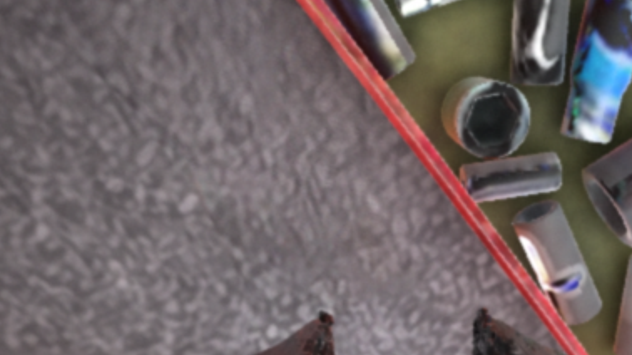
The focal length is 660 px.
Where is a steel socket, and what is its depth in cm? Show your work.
Position in the image: (517, 174)
Edges: (508, 158), (513, 195)
Span in the image = sqrt((513 - 508)**2 + (195 - 158)**2) = 37 px
Physical span ~ 1.4 cm
Depth = focal length * physical span / span in the image = 660 * 1.4 / 37 = 25.0 cm
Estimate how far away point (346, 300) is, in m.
0.27
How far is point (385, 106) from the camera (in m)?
0.20
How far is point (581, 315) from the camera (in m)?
0.26
